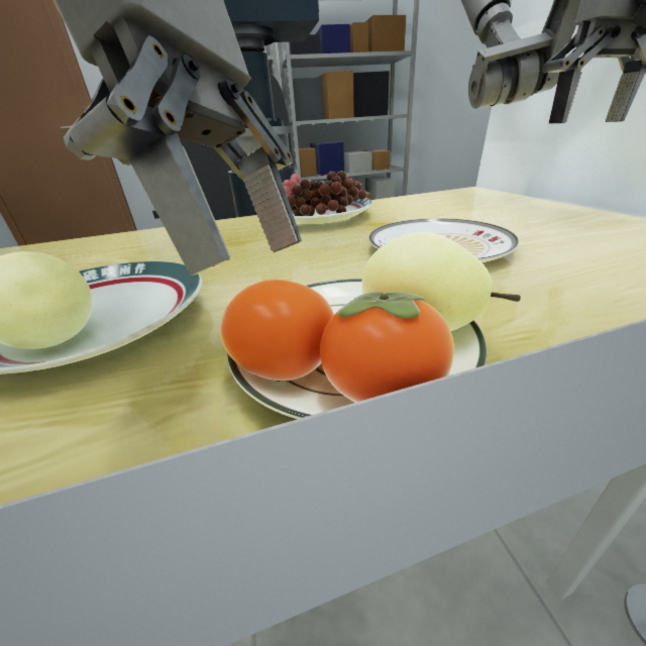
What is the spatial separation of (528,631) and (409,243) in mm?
873

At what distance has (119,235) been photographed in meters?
0.596

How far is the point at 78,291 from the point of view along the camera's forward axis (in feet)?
0.823

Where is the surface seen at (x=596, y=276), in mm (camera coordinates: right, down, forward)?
(276, -47, 329)

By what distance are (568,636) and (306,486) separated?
2.893ft

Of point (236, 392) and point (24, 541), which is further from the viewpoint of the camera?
point (236, 392)

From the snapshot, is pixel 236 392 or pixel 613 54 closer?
pixel 236 392

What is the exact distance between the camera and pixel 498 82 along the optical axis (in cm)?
51.3

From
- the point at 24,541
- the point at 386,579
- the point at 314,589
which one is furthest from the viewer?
the point at 386,579

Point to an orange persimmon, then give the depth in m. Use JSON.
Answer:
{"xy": [275, 337], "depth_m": 0.179}

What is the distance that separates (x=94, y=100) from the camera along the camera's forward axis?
14.1 centimetres

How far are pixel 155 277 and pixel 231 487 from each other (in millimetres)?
302

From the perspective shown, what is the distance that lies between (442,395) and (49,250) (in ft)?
2.150

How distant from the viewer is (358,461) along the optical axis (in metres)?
0.150

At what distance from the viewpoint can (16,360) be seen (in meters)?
0.245

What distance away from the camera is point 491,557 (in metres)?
0.762

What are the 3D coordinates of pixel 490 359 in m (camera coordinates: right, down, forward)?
(0.116, 0.026, 0.226)

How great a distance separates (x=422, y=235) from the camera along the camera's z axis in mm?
215
